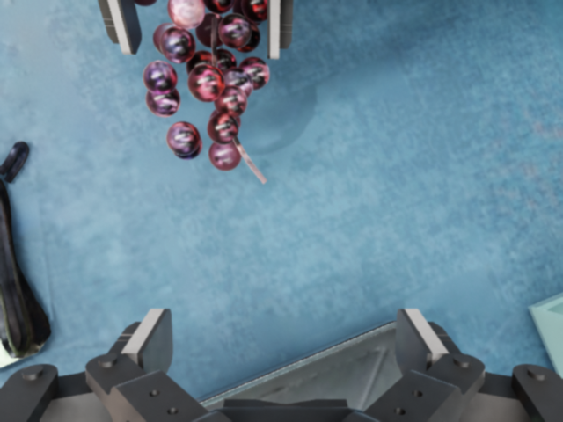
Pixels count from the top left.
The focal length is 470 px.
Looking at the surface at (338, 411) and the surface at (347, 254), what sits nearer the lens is the surface at (338, 411).
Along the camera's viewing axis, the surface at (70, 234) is 36.4 cm out.
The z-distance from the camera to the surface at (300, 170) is 36.7 cm.
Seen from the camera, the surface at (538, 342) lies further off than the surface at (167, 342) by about 18.7 cm.
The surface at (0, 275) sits 35.3 cm from the camera.
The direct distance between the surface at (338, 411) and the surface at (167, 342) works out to 8.1 cm.
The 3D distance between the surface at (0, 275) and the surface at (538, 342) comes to 40.9 cm.
